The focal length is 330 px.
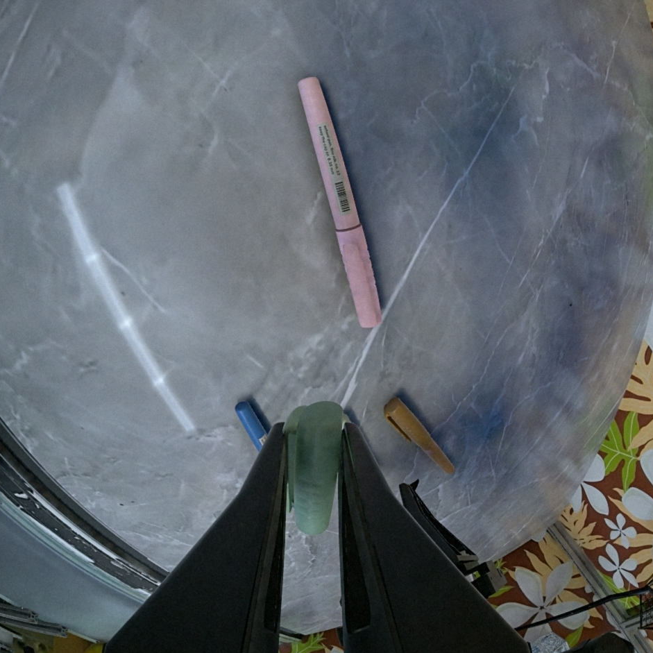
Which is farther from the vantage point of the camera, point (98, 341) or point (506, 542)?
point (506, 542)

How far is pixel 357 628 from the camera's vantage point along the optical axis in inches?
2.55

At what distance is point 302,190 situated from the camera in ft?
0.506

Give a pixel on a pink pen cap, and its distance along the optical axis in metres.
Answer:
(361,264), 0.161 metres

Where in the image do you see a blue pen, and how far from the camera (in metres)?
(257, 427), 0.201 metres

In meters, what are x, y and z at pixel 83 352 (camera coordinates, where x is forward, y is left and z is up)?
(0.160, 0.143, -0.016)

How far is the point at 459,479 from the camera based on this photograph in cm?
31.8

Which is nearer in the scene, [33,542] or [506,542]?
[33,542]

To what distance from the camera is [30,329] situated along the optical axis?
14.4cm

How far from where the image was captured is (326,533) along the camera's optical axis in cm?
30.3

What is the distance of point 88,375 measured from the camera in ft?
0.547

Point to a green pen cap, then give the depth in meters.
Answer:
[311,472], 0.090 meters

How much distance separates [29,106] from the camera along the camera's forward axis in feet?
0.307

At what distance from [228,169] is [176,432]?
0.543ft

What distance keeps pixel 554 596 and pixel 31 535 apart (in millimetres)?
1029

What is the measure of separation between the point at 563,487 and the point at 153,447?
68.5 centimetres

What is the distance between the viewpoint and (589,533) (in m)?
0.513

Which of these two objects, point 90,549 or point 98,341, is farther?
point 90,549

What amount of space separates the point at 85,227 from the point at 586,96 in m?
0.346

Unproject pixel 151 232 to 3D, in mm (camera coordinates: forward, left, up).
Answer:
(144, 86, 46)

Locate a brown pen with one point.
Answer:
(394, 406)
